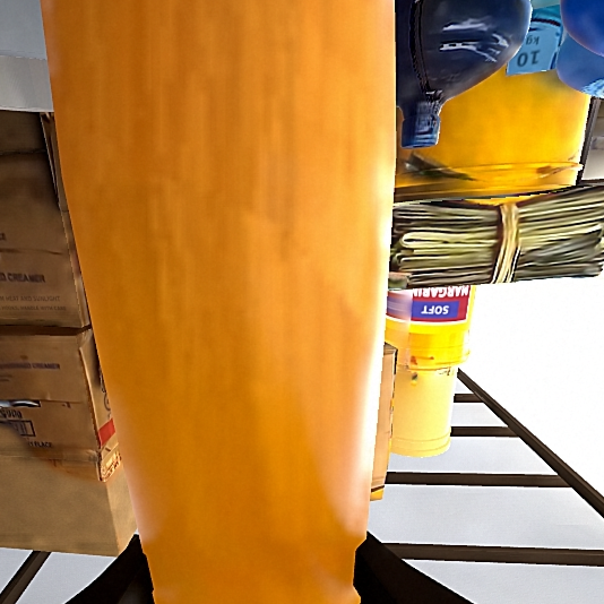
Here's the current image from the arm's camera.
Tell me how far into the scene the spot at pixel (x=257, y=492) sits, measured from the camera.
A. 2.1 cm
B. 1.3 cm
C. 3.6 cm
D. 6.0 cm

D. 6.0 cm

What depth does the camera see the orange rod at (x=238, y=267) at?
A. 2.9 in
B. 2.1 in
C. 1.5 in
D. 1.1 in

B. 2.1 in

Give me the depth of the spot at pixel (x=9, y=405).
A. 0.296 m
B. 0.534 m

B. 0.534 m

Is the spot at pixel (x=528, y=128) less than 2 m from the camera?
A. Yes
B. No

A. Yes

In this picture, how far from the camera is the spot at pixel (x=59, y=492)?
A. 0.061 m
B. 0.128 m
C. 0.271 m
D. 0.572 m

D. 0.572 m

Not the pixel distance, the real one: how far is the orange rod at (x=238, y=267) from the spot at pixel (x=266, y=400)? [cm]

1.8 cm

